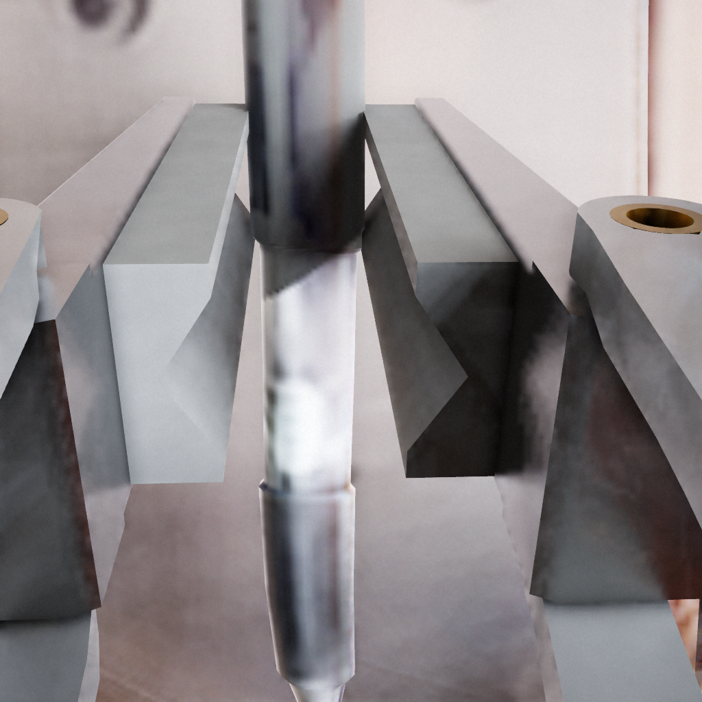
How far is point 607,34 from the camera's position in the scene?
150mm

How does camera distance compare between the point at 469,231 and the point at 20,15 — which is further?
the point at 20,15

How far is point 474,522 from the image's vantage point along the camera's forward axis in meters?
0.187

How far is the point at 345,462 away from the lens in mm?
130

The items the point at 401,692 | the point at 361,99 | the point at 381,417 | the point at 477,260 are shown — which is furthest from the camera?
the point at 401,692

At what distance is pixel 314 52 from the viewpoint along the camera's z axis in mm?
104

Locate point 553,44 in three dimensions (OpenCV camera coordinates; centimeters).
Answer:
(3.6, -5.5, 15.0)

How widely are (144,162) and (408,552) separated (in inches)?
5.10

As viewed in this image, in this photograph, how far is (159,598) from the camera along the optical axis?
0.625ft

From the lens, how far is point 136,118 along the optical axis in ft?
0.496

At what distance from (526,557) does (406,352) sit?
2.5 centimetres

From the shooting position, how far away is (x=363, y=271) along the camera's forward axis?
16.4 centimetres

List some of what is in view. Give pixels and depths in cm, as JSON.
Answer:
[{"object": "pen", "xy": [304, 380], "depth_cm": 12.1}]

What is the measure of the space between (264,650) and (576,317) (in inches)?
6.63

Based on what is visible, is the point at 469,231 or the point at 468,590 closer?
the point at 469,231

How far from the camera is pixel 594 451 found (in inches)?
2.09

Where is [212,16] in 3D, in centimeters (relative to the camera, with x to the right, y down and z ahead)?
(-2.4, -5.8, 14.5)

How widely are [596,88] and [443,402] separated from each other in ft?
0.354
